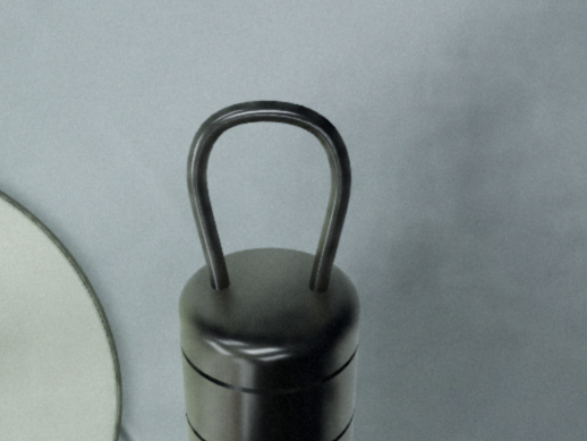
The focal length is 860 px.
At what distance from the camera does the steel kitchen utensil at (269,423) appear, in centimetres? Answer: 6.9
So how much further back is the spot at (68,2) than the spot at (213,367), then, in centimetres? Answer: 18.4
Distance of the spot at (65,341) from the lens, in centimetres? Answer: 26.7
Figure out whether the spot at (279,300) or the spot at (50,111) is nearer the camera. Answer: spot at (279,300)
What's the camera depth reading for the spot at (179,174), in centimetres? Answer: 25.7
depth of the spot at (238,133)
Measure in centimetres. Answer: 25.2
